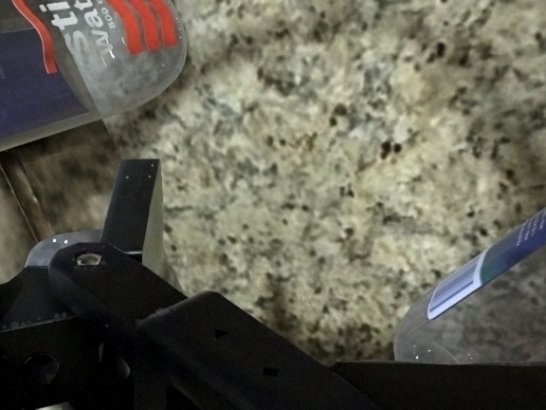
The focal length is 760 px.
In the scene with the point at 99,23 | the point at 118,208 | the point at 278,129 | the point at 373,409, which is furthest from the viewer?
the point at 278,129

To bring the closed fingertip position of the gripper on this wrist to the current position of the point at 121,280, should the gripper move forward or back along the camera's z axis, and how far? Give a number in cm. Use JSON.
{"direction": "back", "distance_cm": 6.6}

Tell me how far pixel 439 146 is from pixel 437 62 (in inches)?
1.41

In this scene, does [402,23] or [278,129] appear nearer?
[402,23]

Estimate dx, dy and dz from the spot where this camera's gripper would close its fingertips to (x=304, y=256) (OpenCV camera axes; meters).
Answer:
(-0.004, 0.030, 0.205)

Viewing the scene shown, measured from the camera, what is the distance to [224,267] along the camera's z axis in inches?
15.86

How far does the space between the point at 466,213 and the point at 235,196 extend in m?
0.116

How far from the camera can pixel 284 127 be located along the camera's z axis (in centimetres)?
36.0

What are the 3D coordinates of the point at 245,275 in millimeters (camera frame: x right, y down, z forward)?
(-15, 37, 398)

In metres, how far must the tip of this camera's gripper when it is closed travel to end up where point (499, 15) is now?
0.162

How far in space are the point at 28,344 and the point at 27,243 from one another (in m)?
0.239

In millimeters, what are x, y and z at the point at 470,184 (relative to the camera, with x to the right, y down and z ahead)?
(84, -9, 327)

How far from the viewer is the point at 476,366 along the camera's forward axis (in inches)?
3.96

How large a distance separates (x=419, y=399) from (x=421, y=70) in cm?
24.6

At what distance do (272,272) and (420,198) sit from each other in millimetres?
90

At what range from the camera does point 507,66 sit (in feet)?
1.001

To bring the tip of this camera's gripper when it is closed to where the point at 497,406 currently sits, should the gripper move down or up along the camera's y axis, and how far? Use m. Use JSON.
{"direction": "down", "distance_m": 0.029}

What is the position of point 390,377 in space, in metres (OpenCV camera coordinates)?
(0.015, 0.022, 0.097)

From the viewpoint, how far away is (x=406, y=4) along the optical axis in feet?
1.037

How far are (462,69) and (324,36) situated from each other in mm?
62

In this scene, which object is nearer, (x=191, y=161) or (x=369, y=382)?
(x=369, y=382)

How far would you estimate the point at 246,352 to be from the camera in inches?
3.44

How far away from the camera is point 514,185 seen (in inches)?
12.53

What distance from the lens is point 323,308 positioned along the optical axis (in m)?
0.381

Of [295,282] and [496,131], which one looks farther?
[295,282]

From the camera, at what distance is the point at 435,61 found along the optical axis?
1.042ft

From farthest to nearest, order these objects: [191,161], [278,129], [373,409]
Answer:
[191,161] → [278,129] → [373,409]
